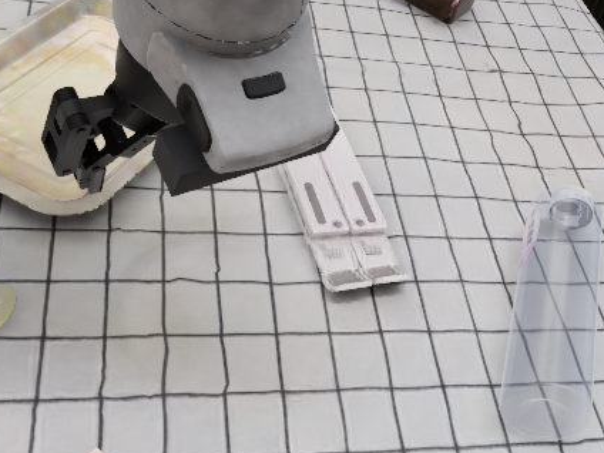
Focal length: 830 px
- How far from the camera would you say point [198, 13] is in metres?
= 0.367
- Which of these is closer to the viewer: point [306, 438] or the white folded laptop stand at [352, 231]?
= point [306, 438]
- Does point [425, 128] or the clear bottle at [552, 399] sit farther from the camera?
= point [425, 128]
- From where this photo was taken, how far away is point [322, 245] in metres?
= 0.645
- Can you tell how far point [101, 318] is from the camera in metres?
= 0.581
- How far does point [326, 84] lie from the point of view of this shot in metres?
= 0.800
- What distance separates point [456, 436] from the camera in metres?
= 0.556
